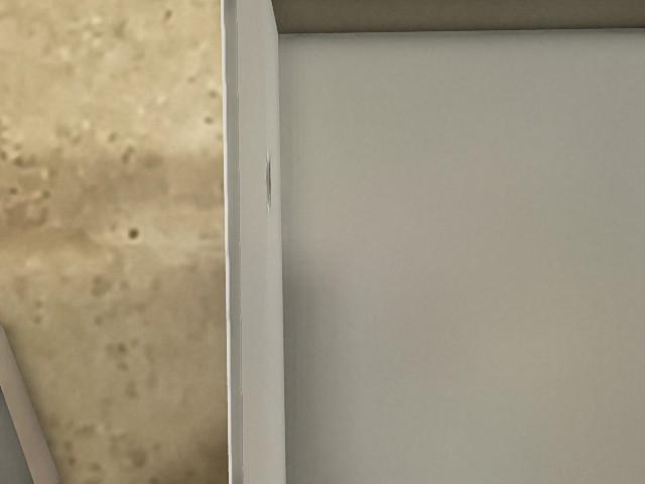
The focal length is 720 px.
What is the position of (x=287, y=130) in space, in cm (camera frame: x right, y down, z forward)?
(-0.8, -2.5, 16.1)

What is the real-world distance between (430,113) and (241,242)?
3.30 inches

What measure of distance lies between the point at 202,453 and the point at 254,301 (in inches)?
8.82

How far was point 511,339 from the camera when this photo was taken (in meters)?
0.158

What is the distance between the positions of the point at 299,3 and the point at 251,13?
0.042 meters

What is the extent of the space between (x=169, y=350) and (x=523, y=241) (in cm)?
19.2

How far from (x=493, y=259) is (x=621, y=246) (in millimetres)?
28

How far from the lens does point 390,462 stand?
0.512 ft

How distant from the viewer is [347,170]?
0.160 metres

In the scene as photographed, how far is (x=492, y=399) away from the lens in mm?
157

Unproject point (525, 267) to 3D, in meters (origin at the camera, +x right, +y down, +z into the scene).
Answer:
(0.045, 0.006, 0.159)

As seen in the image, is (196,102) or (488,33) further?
(196,102)

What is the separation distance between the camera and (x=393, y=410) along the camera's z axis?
157 mm

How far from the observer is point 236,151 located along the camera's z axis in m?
0.101

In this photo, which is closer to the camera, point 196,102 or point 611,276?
point 611,276

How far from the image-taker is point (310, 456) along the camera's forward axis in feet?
0.513

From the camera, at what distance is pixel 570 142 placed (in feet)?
0.527

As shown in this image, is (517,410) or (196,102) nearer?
(517,410)

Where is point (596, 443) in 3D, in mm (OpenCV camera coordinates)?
(59, 43, 156)

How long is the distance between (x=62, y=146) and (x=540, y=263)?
230 millimetres

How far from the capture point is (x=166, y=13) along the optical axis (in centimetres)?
31.9
